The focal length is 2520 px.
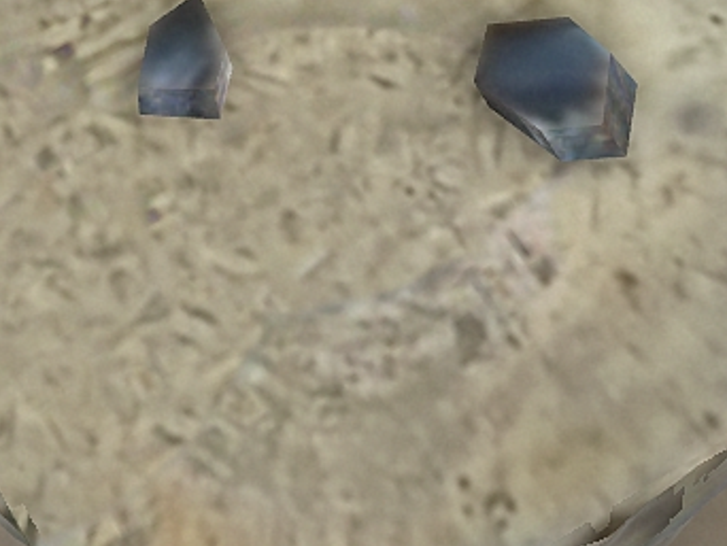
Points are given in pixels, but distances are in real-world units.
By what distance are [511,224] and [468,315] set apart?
0.107 ft

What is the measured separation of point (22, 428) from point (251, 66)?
0.136 m

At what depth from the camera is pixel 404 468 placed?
733mm

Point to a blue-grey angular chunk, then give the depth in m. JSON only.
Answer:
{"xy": [194, 90], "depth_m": 0.779}

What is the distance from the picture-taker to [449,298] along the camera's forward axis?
2.475 feet

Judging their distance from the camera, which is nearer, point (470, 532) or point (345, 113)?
point (470, 532)

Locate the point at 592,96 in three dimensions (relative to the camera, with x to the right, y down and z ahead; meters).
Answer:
(0.069, -0.054, 0.762)

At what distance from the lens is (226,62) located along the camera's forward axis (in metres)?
0.787

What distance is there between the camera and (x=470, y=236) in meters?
0.762

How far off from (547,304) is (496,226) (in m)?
0.030

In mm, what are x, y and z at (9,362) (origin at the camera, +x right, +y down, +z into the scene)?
(-106, 27, 755)

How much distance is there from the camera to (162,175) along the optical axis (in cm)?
77.8

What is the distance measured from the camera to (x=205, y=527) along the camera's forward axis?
730 mm

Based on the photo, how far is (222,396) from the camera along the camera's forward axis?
746mm

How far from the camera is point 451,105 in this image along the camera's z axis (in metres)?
0.781
